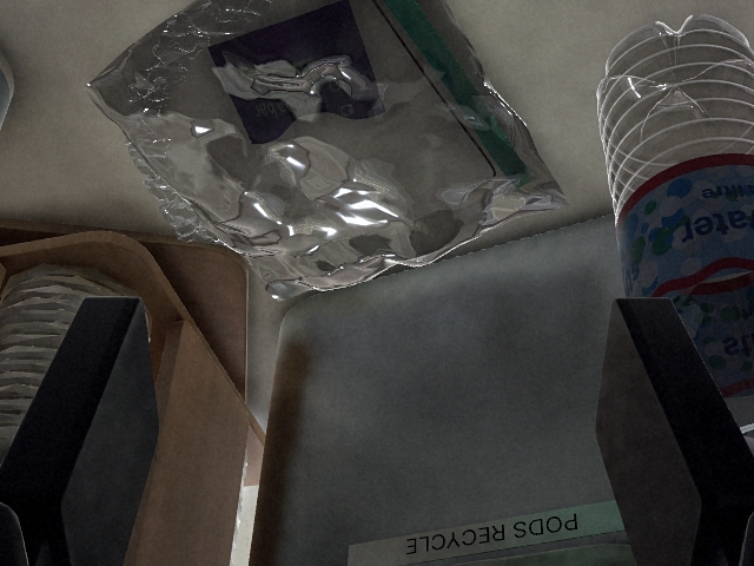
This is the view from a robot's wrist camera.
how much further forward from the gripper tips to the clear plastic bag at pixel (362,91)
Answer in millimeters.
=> ~265 mm
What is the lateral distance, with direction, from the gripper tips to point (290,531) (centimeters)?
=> Left 3.3 cm
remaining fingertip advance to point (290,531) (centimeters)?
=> ~21.0 cm
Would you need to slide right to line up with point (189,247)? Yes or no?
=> No
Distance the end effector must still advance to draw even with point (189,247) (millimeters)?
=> ~323 mm
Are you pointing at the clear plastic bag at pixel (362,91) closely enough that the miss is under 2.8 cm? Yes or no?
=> No
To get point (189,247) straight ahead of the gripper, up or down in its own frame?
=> Down
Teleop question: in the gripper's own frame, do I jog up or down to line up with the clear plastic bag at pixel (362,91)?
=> Down
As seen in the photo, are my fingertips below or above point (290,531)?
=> Above
